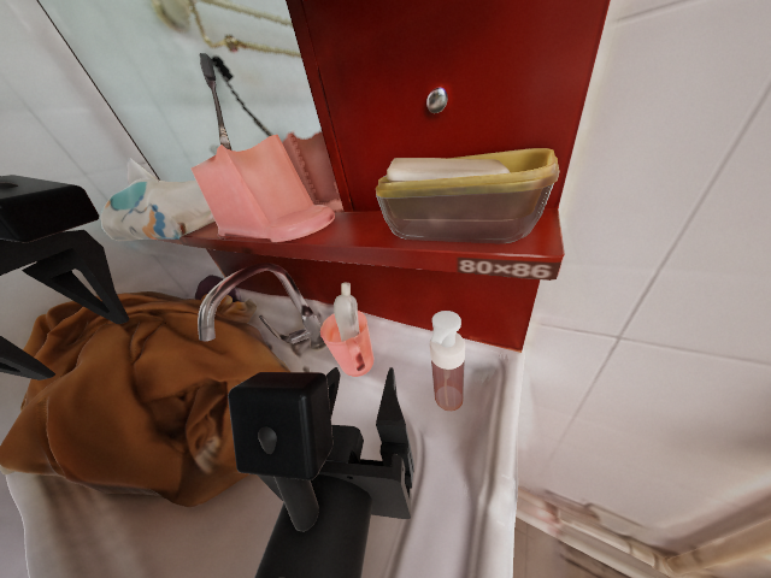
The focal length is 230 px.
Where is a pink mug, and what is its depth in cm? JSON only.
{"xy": [358, 351], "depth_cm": 35.0}
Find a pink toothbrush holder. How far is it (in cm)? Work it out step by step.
Position in the image: (249, 184)
Opposite edges: (245, 150), (282, 241)
Size in the image = sqrt((282 - 245)^2 + (241 - 150)^2) = 98 px
Real size: about 12.9 cm
Depth = focal length * real size / size in the image = 230 * 12.9 / 98 = 30.3 cm
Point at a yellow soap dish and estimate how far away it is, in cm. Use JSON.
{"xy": [540, 164], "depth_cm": 19.5}
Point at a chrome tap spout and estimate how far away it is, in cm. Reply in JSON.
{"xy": [202, 325], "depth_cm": 30.7}
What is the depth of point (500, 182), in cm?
15.2
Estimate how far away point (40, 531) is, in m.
0.30
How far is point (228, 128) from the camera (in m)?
0.35
